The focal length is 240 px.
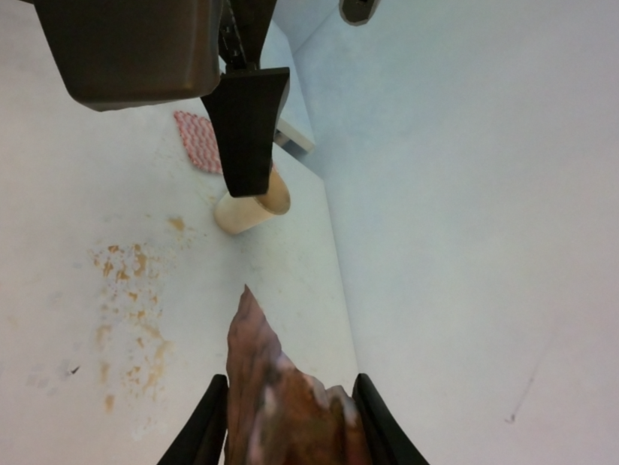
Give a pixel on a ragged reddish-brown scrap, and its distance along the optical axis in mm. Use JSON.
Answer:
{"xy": [267, 393], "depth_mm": 86}

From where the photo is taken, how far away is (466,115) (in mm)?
486

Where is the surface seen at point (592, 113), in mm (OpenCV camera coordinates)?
(376, -159, 375)

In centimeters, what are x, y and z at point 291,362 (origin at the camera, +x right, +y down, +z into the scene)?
(-0.8, 4.9, 9.1)

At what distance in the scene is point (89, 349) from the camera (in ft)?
0.560

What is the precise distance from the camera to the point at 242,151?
0.135 metres

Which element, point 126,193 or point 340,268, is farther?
point 340,268

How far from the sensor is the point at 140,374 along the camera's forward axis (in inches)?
7.49

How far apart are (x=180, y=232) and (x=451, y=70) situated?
0.613m

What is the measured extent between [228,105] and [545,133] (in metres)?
0.475

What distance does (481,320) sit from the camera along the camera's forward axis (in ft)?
1.197

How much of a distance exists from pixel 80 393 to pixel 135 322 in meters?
0.057

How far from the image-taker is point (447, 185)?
18.17 inches

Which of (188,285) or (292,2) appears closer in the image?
(188,285)

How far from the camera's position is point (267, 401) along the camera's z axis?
0.085 meters

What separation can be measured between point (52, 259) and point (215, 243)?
155 mm

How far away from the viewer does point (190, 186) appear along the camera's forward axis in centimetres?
31.0

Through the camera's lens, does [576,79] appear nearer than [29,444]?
No
